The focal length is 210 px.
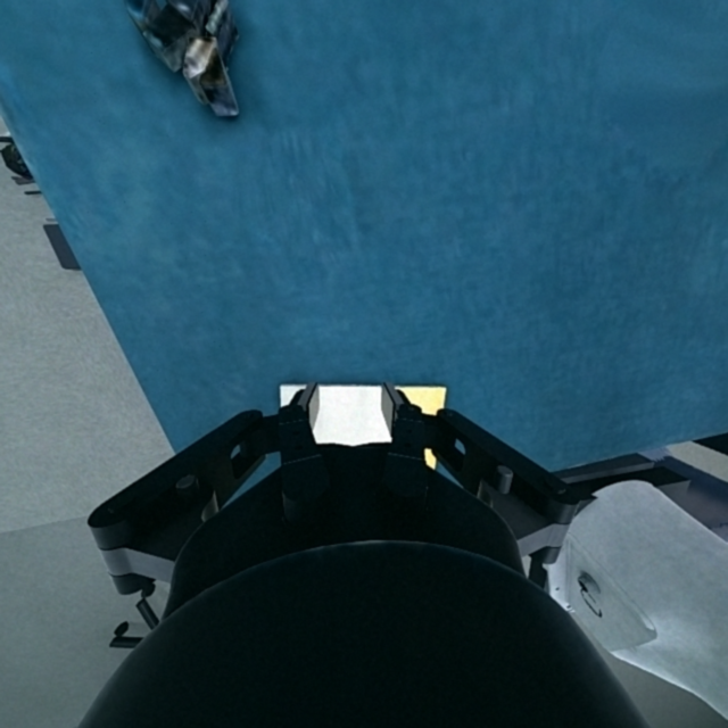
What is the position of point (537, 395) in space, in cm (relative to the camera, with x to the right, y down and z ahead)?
(18.6, 3.3, 22.8)

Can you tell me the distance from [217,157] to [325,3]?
114 millimetres

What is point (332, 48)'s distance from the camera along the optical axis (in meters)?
0.139

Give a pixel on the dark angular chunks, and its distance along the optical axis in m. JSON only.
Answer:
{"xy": [180, 29], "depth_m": 0.119}

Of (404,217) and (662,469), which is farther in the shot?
(662,469)

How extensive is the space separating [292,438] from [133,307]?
0.193 meters

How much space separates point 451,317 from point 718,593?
1.031 feet

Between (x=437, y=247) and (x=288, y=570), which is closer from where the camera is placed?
(x=288, y=570)

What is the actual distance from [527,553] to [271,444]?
0.103 m

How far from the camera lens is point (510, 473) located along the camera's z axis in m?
0.071

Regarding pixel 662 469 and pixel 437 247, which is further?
pixel 662 469

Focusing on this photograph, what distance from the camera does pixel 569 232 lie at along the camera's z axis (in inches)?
7.32

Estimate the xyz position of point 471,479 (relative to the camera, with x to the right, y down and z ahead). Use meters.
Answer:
(0.045, 0.048, 0.090)

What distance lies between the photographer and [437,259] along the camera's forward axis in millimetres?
181

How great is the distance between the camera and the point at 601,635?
251 mm

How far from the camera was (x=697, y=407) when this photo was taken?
0.842 ft

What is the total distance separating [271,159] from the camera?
0.151 meters

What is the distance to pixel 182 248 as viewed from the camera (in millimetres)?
160
